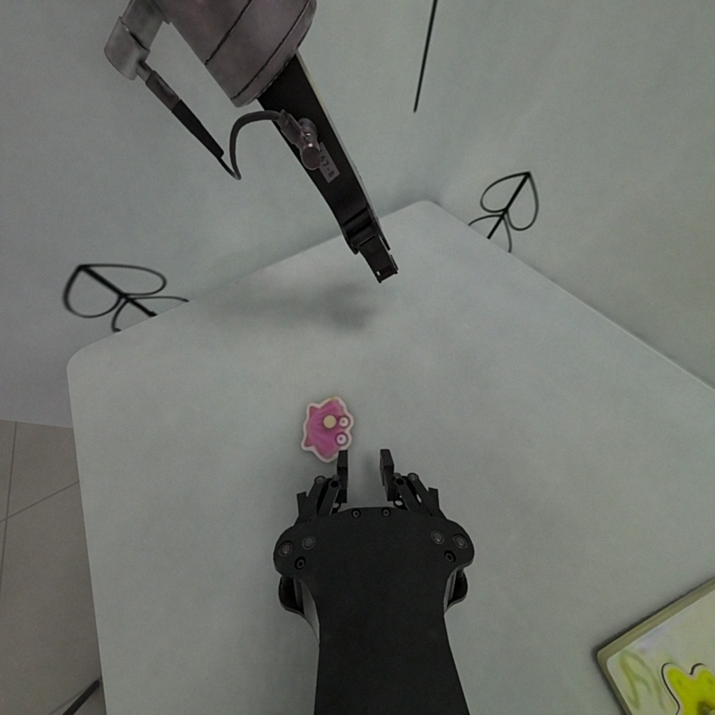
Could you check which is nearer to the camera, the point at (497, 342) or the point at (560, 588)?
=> The point at (560, 588)
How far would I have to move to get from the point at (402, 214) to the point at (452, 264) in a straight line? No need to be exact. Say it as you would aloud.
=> Fifteen centimetres
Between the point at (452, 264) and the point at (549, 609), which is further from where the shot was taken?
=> The point at (452, 264)
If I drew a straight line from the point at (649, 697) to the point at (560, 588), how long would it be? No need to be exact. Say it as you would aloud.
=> Six centimetres
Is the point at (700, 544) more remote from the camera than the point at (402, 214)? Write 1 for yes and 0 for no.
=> 0
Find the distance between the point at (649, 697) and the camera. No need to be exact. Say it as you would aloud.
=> Fourteen centimetres
